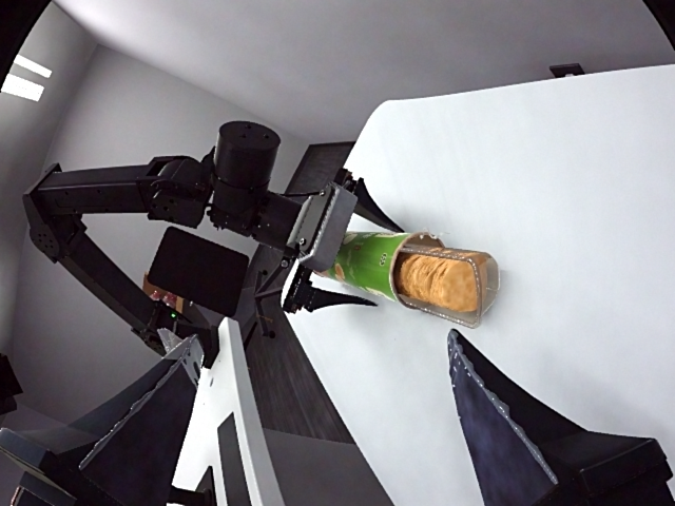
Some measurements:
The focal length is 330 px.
What's the range from the camera to the point at (430, 110)?
1. 439 mm 2. 215 mm
-> 1
What's the range from the camera to the point at (272, 209)?
1. 517 mm 2. 327 mm
-> 2
What's the range from the camera to the point at (413, 169)?
1. 230 mm 2. 420 mm
-> 2
What's the range from the camera to the point at (558, 24)?
1. 1208 mm 2. 725 mm 3. 2014 mm 4. 435 mm
-> 4
What's the range from the camera to the point at (134, 200)?
1. 315 mm 2. 220 mm 3. 154 mm
-> 1
What's the range from the camera to the point at (629, 365)?
1. 132 mm 2. 83 mm 3. 53 mm
-> 1
